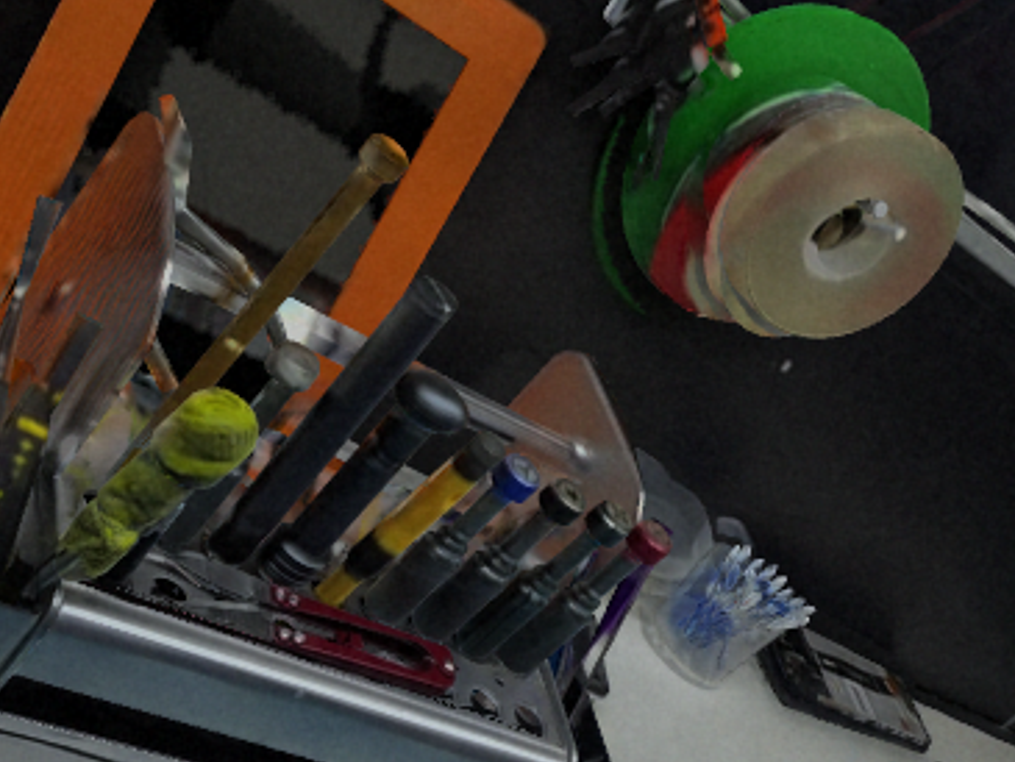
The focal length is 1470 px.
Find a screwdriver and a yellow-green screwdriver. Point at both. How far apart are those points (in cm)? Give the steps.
Screwdriver: pixel (602, 521), depth ≈ 47.2 cm
Yellow-green screwdriver: pixel (129, 535), depth ≈ 38.6 cm
Gap across the image ≈ 12.6 cm
Depth gap = 47.2 - 38.6 = 8.6 cm
Distance = √(gap across the image² + depth gap²) = √(12.6² + 8.6²) = 15.3 cm
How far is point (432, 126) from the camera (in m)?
0.614
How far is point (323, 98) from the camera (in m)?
0.588
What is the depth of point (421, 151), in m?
0.615
